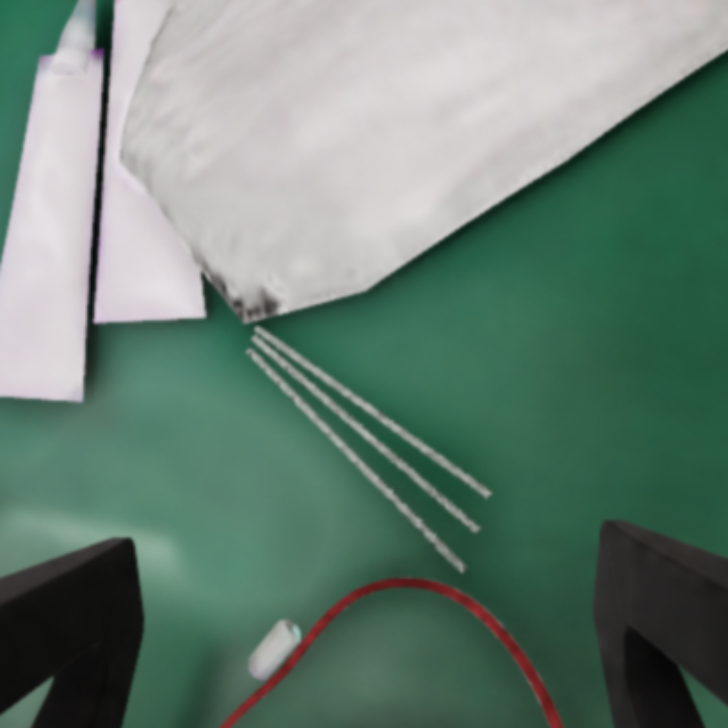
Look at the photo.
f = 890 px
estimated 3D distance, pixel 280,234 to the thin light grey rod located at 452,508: 8.9 cm
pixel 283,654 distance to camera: 23.9 cm
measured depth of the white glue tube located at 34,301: 27.8 cm
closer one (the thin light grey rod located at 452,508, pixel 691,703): pixel 691,703
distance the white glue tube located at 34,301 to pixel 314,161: 10.1 cm
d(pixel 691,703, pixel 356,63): 19.1 cm
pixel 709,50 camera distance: 24.3 cm
